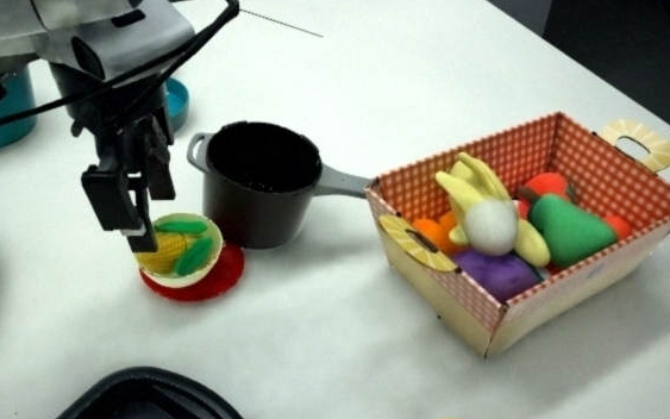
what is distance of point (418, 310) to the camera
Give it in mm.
671 mm
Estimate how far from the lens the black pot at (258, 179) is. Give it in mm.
774 mm
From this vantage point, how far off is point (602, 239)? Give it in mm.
623 mm
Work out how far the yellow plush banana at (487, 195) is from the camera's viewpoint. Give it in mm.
648 mm
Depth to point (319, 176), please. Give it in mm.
686 mm
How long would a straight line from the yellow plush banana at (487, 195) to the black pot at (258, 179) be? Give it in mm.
258 mm
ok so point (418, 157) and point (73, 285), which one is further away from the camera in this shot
point (418, 157)
